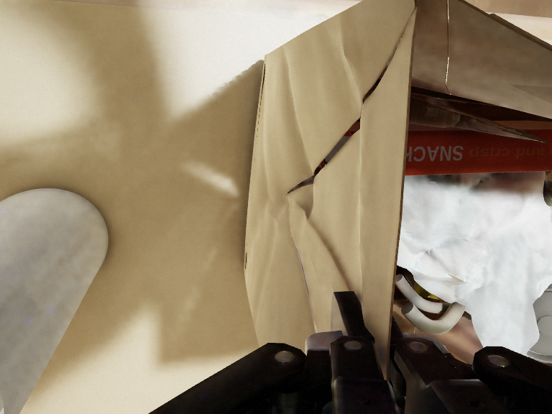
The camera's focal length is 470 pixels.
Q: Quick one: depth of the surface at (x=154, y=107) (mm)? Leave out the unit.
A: 466
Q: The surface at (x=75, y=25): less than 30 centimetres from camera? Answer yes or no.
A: no
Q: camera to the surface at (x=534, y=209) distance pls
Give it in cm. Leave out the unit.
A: 30.7
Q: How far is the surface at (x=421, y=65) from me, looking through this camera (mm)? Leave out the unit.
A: 190
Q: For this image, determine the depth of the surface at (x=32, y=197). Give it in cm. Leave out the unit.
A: 42.6
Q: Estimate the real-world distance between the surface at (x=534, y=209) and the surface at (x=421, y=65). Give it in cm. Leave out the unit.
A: 17.1
